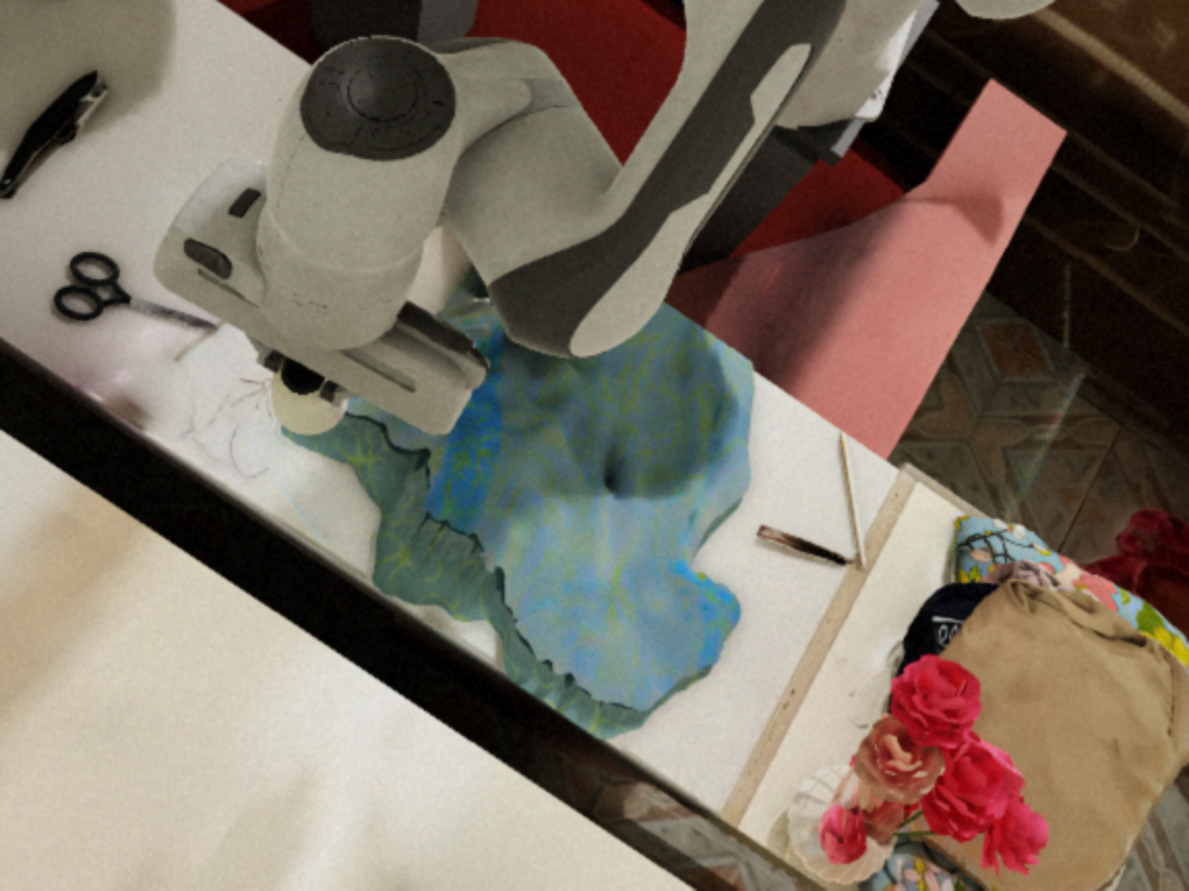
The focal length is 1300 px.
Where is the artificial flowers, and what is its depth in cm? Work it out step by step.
Pixel: (886, 780)
Opposite edges: (933, 834), (944, 659)
Span in pixels = sqrt((944 - 933)**2 + (834 - 659)**2) = 175 px
True span ~ 11.8 cm
Depth = focal length * true span / span in pixels = 1300 * 11.8 / 175 = 87.7 cm
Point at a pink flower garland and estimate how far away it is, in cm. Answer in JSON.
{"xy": [1156, 540], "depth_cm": 217.8}
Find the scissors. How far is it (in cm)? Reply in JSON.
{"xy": [94, 315], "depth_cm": 100.1}
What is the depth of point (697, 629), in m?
1.035
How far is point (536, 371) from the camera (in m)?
1.061
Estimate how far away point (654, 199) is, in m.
0.619
